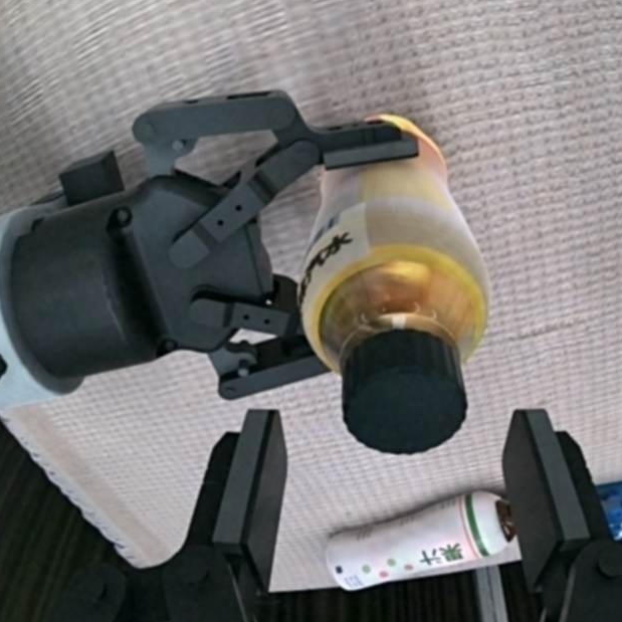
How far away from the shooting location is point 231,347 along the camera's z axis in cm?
23.6

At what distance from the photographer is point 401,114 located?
272mm

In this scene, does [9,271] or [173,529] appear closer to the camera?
[9,271]

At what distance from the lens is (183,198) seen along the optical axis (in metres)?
0.18

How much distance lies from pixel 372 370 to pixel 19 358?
14.6 cm

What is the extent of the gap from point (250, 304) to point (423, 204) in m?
0.09

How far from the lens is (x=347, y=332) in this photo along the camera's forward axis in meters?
0.14

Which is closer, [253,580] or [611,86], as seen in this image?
[253,580]

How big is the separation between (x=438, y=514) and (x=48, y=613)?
591mm

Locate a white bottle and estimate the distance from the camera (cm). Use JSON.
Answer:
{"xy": [449, 521], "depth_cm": 41.9}

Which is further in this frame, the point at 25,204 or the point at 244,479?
the point at 25,204

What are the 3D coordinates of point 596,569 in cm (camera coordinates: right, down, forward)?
(4.7, 4.3, 6.6)

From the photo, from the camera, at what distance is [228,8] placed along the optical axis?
0.25 metres

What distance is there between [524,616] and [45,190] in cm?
93.2

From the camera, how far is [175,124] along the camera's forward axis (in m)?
0.17

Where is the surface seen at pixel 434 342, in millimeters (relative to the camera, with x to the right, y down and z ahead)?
(30, 7, 119)

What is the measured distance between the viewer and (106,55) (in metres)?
0.27

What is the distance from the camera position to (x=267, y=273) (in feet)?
0.68
